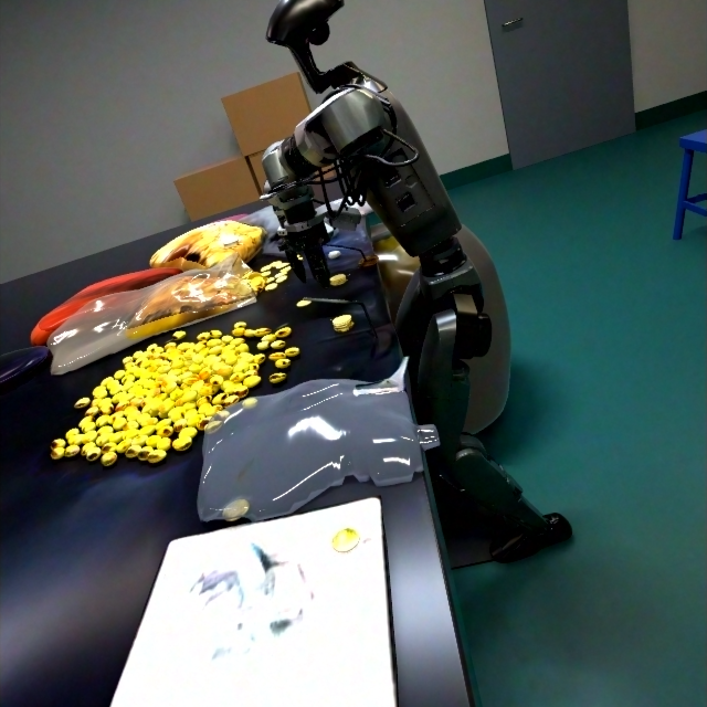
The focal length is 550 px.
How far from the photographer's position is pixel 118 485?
2.437ft

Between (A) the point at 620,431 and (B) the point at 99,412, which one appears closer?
(B) the point at 99,412

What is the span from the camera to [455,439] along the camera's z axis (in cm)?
114.6

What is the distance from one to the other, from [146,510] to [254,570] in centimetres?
21.5

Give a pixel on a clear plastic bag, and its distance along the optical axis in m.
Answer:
(299,428), 0.659 m

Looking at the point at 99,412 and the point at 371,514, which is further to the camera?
the point at 99,412

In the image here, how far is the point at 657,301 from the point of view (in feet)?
7.09

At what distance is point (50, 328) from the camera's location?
1395 millimetres

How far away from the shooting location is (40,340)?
1.41 metres

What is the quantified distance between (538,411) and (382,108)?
133.1cm

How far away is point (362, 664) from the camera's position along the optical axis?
413mm

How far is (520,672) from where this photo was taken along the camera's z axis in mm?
1113

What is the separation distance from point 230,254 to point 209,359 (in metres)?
0.55

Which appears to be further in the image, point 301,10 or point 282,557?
point 301,10

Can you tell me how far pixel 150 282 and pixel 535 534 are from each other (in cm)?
114.2

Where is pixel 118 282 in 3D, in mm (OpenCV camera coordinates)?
(-641, -194, 1506)

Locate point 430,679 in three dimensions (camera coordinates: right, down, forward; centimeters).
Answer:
(5.5, 23.3, 39.3)

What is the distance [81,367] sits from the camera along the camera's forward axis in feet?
3.96
